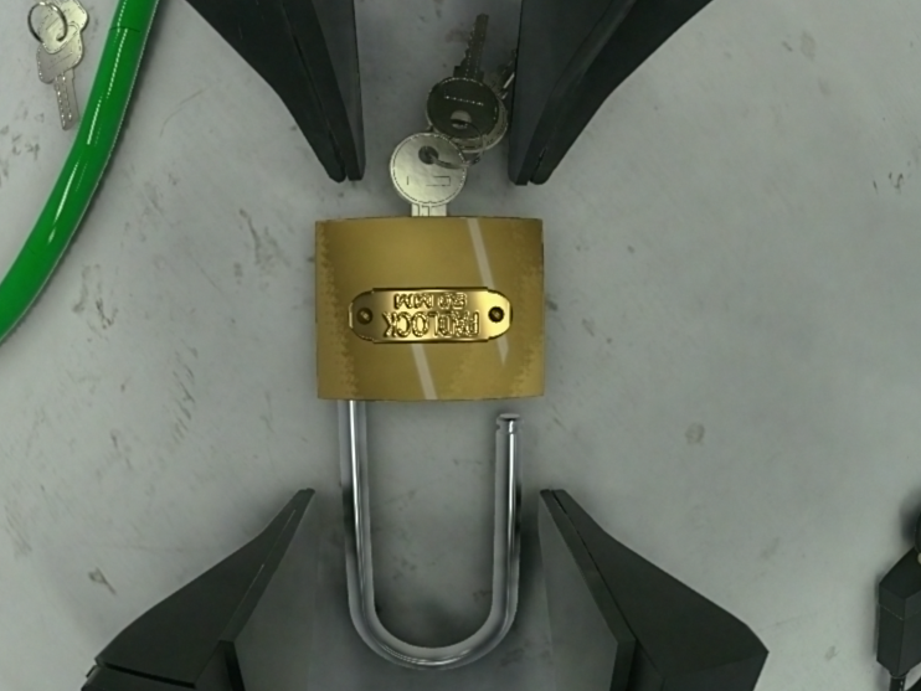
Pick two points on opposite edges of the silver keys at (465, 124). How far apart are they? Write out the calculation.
Actual span ≈ 2.2 cm
Edges: (425, 99), (495, 143)
Span in the image = √((495 − 425)² + (143 − 99)²) = 83 px
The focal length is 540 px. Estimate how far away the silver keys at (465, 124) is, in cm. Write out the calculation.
Distance = focal length × actual span / span in the image = 540 × 2.2 / 83 = 14.3 cm
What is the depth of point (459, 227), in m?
0.128
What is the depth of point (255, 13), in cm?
7.1
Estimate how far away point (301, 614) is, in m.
0.114
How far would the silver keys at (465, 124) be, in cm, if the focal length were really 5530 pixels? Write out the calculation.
Distance = focal length × actual span / span in the image = 5530 × 2.2 / 83 = 146.6 cm
